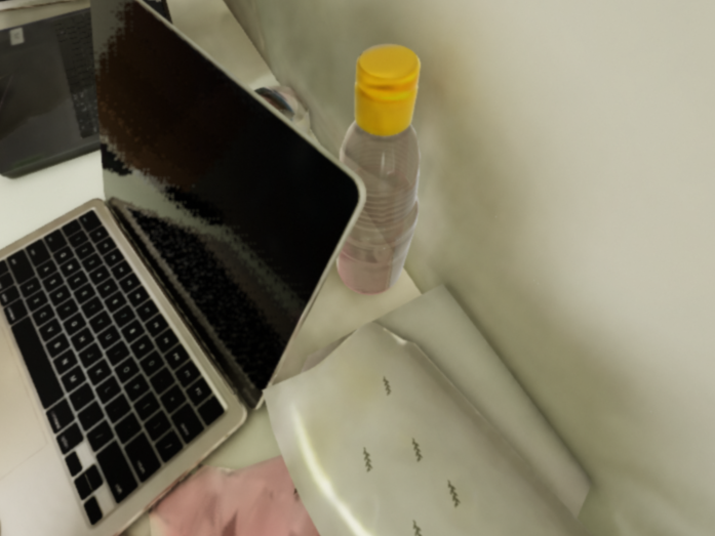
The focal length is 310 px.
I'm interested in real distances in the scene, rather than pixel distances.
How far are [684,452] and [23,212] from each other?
58.4 centimetres

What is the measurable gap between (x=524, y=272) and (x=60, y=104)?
1.987 ft

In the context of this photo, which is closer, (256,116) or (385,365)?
(256,116)

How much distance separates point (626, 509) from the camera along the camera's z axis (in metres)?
0.176

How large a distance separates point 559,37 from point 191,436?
0.320 meters

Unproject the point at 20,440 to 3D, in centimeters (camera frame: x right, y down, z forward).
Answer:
(-26.9, 13.7, 23.6)

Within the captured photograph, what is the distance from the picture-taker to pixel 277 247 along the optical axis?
177 mm

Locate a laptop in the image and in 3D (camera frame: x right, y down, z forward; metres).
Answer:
(259, 235), at (-0.060, -0.020, 0.185)

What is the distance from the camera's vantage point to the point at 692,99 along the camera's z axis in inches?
3.35

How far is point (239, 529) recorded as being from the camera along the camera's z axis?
0.212 meters

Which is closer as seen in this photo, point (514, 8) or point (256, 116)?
point (514, 8)

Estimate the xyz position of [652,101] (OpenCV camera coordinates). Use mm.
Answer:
(86, -49, 93)

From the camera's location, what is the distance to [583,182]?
0.395ft

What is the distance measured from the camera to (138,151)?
0.853ft

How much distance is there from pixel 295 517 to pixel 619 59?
0.963 ft

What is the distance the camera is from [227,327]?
242 mm

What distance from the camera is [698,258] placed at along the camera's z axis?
0.324ft

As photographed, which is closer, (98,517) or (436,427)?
(436,427)
